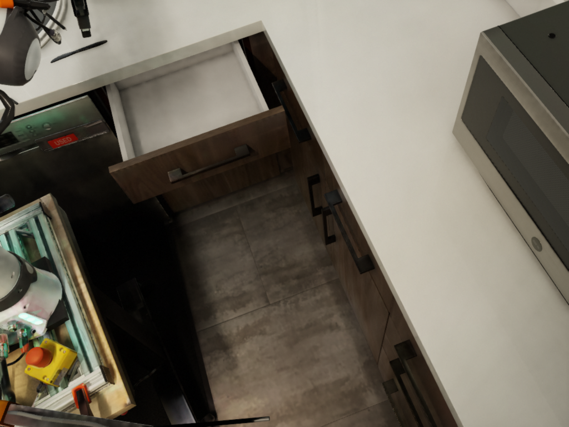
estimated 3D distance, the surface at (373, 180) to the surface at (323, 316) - 0.9 m.
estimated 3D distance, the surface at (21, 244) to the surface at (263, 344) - 0.9 m.
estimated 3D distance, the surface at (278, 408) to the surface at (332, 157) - 1.0 m.
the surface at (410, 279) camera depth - 1.0 m.
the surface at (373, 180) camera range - 1.1 m.
